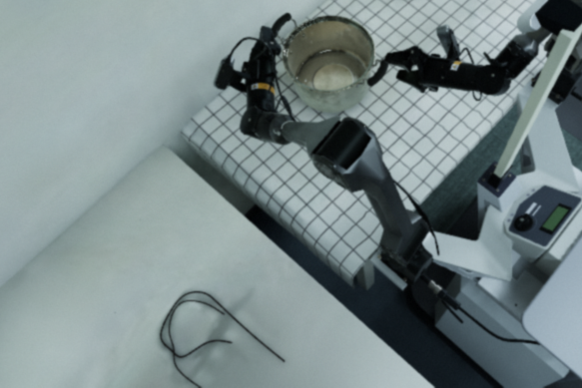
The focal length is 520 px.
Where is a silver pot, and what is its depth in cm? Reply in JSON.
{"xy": [328, 62], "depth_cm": 141.0}
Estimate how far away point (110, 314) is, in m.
1.15
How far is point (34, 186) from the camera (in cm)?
107.1
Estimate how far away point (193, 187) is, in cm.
126.8
